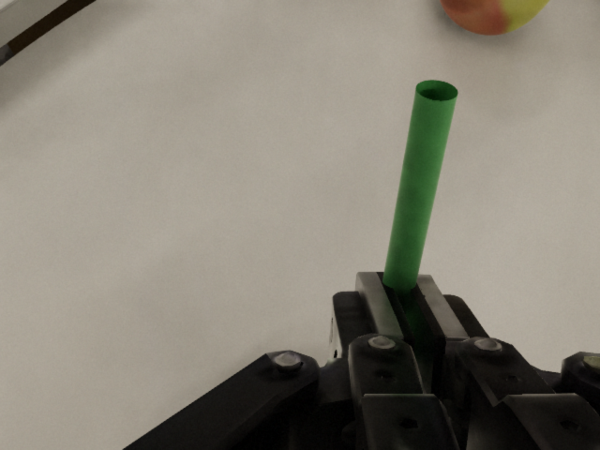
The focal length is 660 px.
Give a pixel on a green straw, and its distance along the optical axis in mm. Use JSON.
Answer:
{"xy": [437, 110], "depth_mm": 124}

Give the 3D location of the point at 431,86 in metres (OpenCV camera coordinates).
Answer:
(0.026, -0.027, 0.129)

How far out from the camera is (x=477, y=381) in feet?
0.373

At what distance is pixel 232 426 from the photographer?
0.100 meters

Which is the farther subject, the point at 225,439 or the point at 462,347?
the point at 462,347

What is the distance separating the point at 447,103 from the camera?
0.123 m

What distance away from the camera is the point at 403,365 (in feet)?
0.382

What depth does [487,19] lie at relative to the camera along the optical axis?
1.185 feet

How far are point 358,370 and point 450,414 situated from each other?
0.027 m

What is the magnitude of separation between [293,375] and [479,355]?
35 millimetres

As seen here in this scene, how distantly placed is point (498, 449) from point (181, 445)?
0.162 feet

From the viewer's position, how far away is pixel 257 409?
0.342 ft

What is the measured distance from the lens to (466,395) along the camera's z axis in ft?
0.405

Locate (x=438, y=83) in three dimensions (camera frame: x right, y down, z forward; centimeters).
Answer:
(2.7, -2.7, 12.9)

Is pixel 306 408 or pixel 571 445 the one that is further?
pixel 306 408

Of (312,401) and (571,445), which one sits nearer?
(571,445)

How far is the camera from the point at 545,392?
10.9cm
